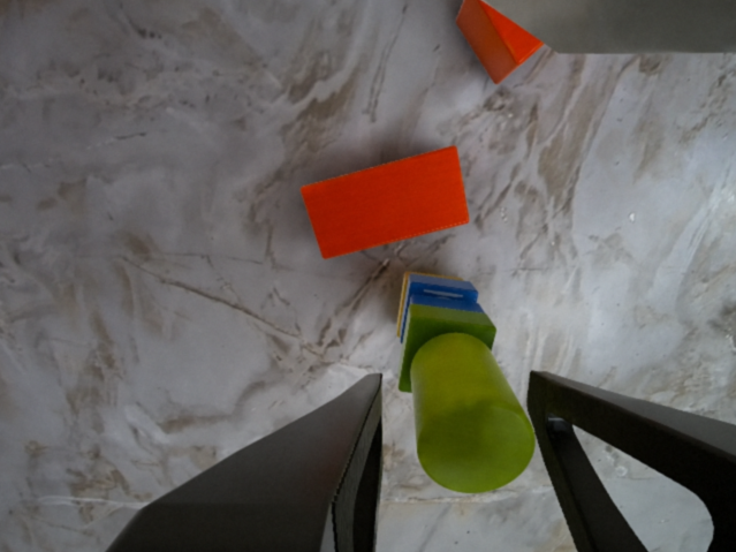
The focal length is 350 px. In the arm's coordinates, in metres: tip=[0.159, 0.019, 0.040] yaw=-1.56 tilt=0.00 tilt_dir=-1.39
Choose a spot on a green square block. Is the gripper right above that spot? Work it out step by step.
Green square block: pixel (475, 323)
Going straight down, the gripper lands at: (451, 368)
Offset right in the image ≈ 0.007 m
Offset up in the image ≈ 0.016 m
Image right, in the arm's axes = (cos(yaw), sin(yaw)) = (cos(-1.56), sin(-1.56)) = (0.011, -1.000)
Image up, in the arm's axes = (-sin(yaw), cos(yaw)) = (1.000, 0.011)
Move = offset right * image right + offset up * image up = 0.007 * (0.011, -1.000) + 0.016 * (1.000, 0.011) = (0.016, -0.007) m
Goal = tip + move = (0.159, 0.019) + (0.016, -0.007) = (0.175, 0.012) m
Length of the move = sqrt(0.016^2 + (-0.007)^2) = 0.017 m
Lined up (within 0.02 m)? 0.017 < 0.02, so yes
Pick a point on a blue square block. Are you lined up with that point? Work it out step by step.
Blue square block: pixel (445, 286)
Going straight down, the gripper lands at: (451, 368)
Offset right in the image ≈ 0.000 m
Offset up in the image ≈ 0.020 m
Image right, in the arm's axes = (cos(yaw), sin(yaw)) = (cos(-1.56), sin(-1.56)) = (0.011, -1.000)
Image up, in the arm's axes = (-sin(yaw), cos(yaw)) = (1.000, 0.011)
Move = offset right * image right + offset up * image up = 0.000 * (0.011, -1.000) + 0.020 * (1.000, 0.011) = (0.020, 0.000) m
Goal = tip + move = (0.159, 0.019) + (0.020, 0.000) = (0.179, 0.019) m
Length of the move = sqrt(0.020^2 + 0.000^2) = 0.02000 m
Lined up (within 0.02 m)? 0.02000 >= 0.02, so no
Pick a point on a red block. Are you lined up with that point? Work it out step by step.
Red block: pixel (396, 214)
Going straight down, the gripper lands at: (451, 368)
Offset right in the image ≈ -0.018 m
Offset up in the image ≈ 0.047 m
Image right, in the arm's axes = (cos(yaw), sin(yaw)) = (cos(-1.56), sin(-1.56)) = (0.011, -1.000)
Image up, in the arm's axes = (-sin(yaw), cos(yaw)) = (1.000, 0.011)
Move = offset right * image right + offset up * image up = -0.018 * (0.011, -1.000) + 0.047 * (1.000, 0.011) = (0.047, 0.019) m
Goal = tip + move = (0.159, 0.019) + (0.047, 0.019) = (0.206, 0.038) m
Length of the move = sqrt(0.047^2 + 0.019^2) = 0.051 m
Lined up (within 0.02 m)? 0.051 >= 0.02, so no
